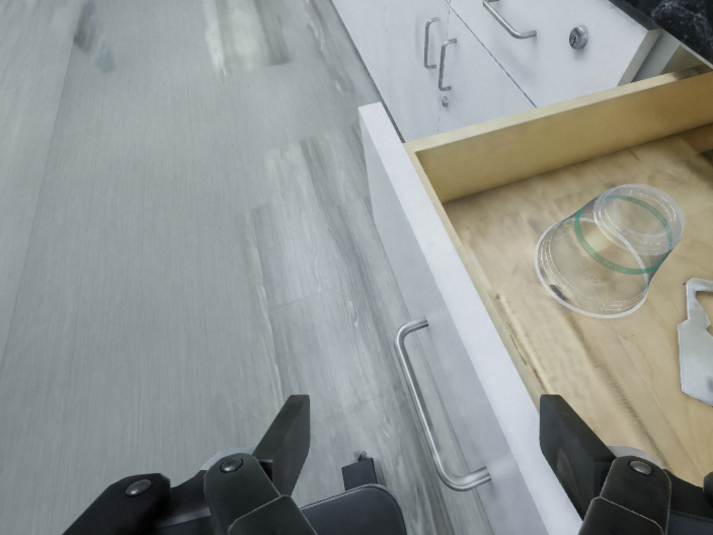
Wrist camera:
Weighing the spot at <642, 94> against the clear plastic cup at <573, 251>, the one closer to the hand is the clear plastic cup.
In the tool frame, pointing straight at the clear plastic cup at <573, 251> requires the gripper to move up.
